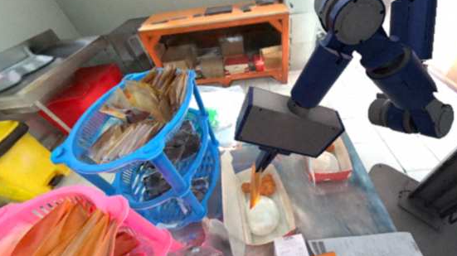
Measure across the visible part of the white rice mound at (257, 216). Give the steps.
Physical size ≈ 8.7 cm
Edges: (245, 219), (278, 211)
Apparent size = √((278 - 245)² + (219 - 211)²) = 34 px
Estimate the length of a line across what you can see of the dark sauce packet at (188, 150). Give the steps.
Physical size ≈ 8.1 cm
Edges: (182, 161), (198, 134)
Apparent size = √((198 - 182)² + (161 - 134)²) = 31 px
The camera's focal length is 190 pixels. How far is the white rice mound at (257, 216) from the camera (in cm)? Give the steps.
Distance = focal length · physical size / apparent size = 190 · 8.7 / 34 = 48.6 cm
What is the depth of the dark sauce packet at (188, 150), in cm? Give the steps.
Distance = focal length · physical size / apparent size = 190 · 8.1 / 31 = 49.6 cm
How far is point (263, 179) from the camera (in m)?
0.556
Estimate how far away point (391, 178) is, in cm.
105.1
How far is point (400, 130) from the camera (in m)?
0.374
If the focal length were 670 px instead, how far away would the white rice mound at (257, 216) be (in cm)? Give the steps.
Distance = focal length · physical size / apparent size = 670 · 8.7 / 34 = 171.4 cm
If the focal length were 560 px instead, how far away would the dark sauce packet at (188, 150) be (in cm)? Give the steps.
Distance = focal length · physical size / apparent size = 560 · 8.1 / 31 = 146.3 cm
